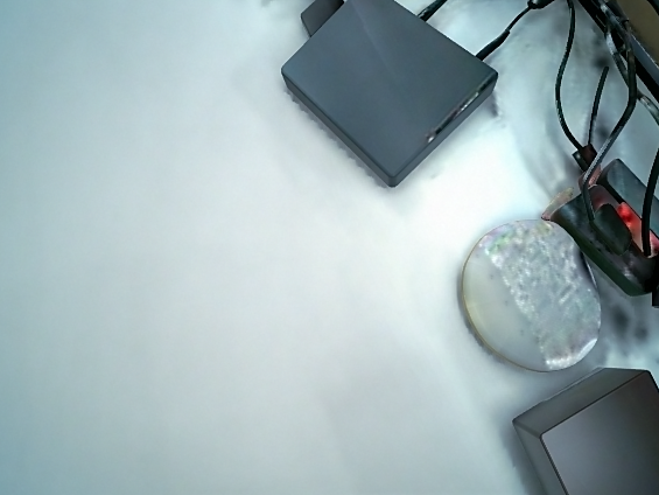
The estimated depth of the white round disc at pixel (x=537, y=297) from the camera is 14.2 inches.
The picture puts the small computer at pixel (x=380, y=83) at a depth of 16.2 inches.
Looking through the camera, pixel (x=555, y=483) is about 12.0 inches away.
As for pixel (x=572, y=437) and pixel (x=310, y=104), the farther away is pixel (x=310, y=104).
